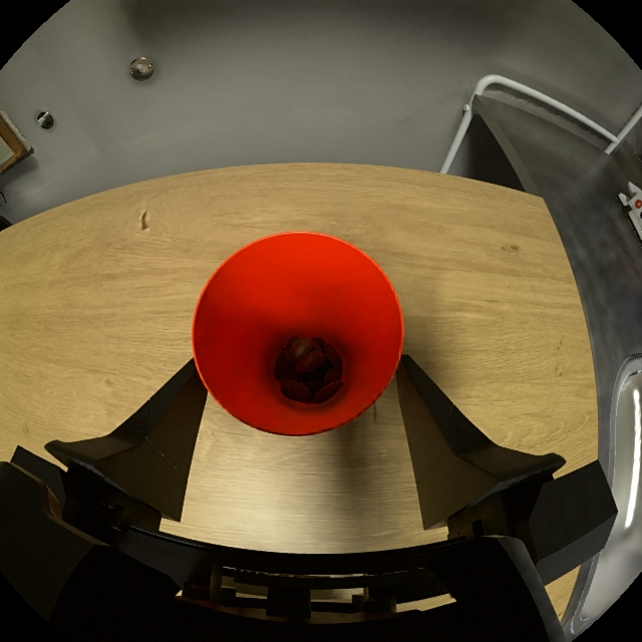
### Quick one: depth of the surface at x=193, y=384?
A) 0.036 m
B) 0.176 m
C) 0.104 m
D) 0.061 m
C

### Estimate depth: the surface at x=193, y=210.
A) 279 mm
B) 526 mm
A

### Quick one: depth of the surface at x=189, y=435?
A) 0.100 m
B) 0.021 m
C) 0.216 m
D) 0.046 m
A

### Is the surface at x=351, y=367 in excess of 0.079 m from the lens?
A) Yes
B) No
A

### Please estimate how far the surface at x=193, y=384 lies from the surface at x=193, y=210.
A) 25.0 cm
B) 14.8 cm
A

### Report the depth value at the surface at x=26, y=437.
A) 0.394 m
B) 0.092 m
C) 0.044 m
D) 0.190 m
D

